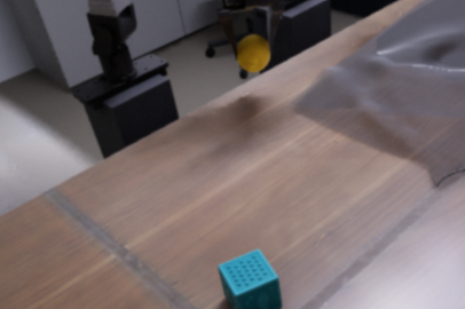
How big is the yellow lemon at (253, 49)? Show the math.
Real size ≈ 6.4 cm
Opposite edges: (253, 34), (253, 72)
Apparent size = 72 - 34 = 38 px
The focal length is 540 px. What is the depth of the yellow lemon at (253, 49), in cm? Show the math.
Distance from the camera = focal length · real size / apparent size = 540 · 6.4 / 38 = 90.9 cm
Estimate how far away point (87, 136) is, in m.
2.675
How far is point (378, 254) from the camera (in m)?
0.694
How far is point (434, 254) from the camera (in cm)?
68.4
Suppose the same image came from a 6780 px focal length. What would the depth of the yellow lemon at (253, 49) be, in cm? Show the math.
Distance from the camera = focal length · real size / apparent size = 6780 · 6.4 / 38 = 1141.9 cm
